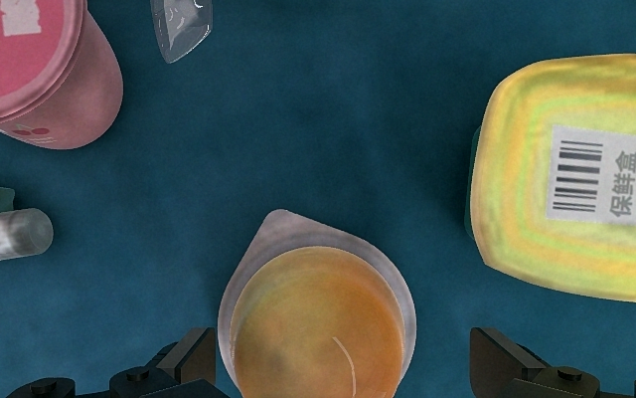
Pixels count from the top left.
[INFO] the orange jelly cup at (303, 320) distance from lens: 5.7 inches
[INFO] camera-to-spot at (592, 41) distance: 7.8 inches
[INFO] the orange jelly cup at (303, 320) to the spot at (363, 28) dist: 5.1 inches
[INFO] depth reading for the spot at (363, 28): 7.7 inches
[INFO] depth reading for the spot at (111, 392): 3.8 inches
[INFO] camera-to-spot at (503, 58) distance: 7.8 inches
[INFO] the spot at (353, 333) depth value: 5.7 inches
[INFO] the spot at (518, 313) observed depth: 7.8 inches
